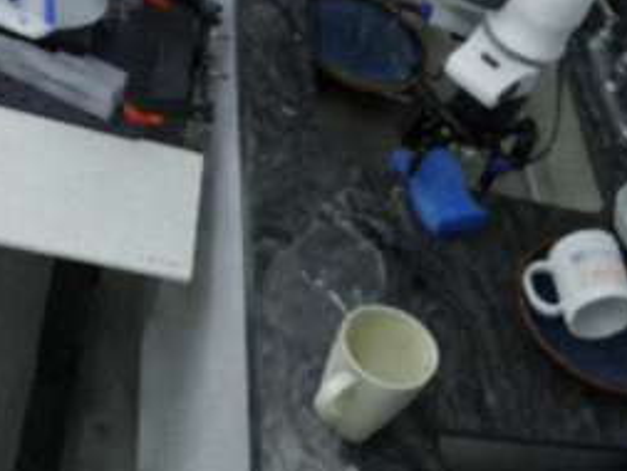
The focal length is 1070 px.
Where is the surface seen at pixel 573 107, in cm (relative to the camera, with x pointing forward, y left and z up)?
(153.4, -37.6, 18.5)

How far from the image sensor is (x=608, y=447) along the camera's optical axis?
110.5 cm

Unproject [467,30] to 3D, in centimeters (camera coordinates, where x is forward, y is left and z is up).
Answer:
(117.4, -16.8, 21.9)

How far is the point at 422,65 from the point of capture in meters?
1.67

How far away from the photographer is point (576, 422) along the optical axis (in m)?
1.11

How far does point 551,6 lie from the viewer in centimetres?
103.9

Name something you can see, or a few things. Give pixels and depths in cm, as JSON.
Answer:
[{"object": "white mug", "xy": [591, 268], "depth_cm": 114.9}, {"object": "clear glass", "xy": [306, 313], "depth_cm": 101.3}]

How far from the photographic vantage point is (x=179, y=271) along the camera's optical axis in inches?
49.27

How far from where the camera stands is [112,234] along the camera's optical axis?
4.136 ft

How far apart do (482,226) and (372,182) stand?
14.0 cm

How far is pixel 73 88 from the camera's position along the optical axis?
136.6 cm

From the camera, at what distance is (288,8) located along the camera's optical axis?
1.45m

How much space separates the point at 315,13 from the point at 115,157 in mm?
478

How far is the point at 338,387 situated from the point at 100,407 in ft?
3.74
